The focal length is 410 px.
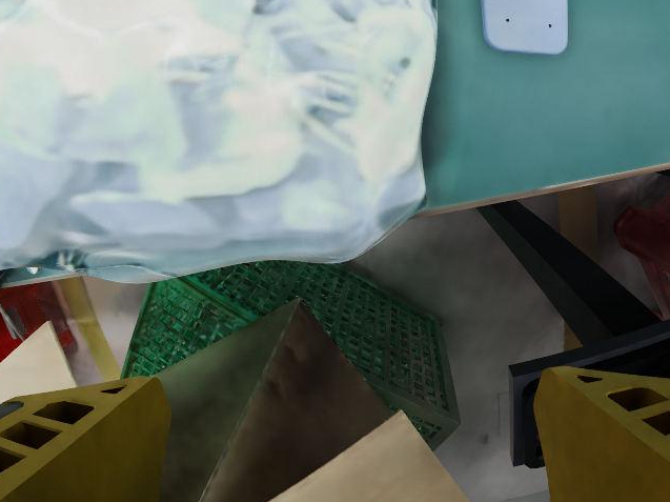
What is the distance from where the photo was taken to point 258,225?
0.171 metres

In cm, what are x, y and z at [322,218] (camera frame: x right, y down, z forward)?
(-0.5, -1.3, 16.5)

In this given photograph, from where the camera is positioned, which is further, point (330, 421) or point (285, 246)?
point (330, 421)

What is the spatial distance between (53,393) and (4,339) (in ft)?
5.346

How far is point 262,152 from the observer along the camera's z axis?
14.9 cm

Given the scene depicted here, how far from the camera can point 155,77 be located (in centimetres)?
12.6

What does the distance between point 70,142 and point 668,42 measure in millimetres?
295

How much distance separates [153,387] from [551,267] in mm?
367

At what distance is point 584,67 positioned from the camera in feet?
0.546

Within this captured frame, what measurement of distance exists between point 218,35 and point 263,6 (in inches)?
0.79

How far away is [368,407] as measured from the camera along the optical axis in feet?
1.946

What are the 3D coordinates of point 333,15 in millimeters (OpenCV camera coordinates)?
(-1, -89, 138)

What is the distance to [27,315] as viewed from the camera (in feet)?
3.489

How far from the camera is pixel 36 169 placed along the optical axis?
0.460 feet

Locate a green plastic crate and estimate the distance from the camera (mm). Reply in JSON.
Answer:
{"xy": [169, 324], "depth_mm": 664}

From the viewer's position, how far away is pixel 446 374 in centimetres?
78.7

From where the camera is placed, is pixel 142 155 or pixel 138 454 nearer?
pixel 138 454

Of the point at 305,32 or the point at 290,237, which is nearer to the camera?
the point at 305,32
